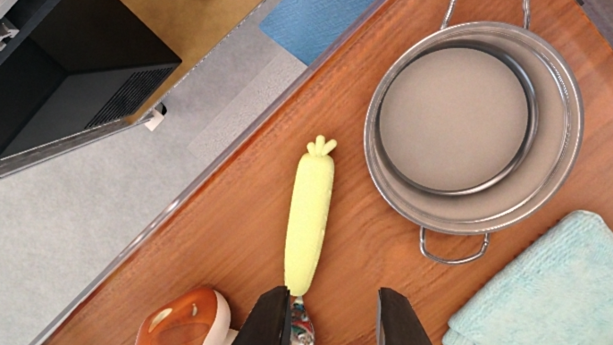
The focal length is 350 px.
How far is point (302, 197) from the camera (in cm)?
18.5
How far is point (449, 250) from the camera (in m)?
0.21
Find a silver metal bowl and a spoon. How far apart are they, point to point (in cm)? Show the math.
Silver metal bowl: pixel (453, 166), depth ~ 19.5 cm
Spoon: pixel (304, 266), depth ~ 19.5 cm
Gap in the image plane ~ 10.0 cm
Depth gap = 19.5 - 19.5 = 0.0 cm
Straight-line distance = sqrt(gap in the image plane**2 + depth gap**2) = sqrt(10.0**2 + 0.0**2) = 10.0 cm
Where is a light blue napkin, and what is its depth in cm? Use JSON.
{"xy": [554, 321], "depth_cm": 20.7}
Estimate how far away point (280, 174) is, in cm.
19.9
